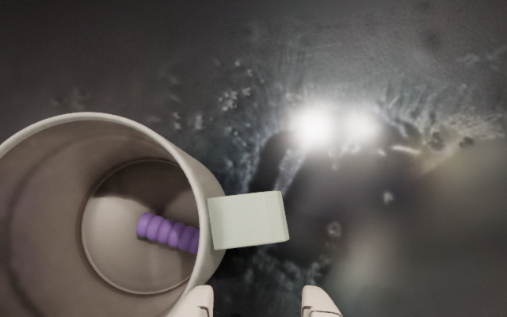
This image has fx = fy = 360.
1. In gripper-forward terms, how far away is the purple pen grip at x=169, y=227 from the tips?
2.8 in.
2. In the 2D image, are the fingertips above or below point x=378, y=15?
Below.
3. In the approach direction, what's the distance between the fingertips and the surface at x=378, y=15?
7.5 in.
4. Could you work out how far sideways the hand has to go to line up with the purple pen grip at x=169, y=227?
Left: 1.8 in.
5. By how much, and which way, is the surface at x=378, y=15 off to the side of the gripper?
Right: 3.3 in.
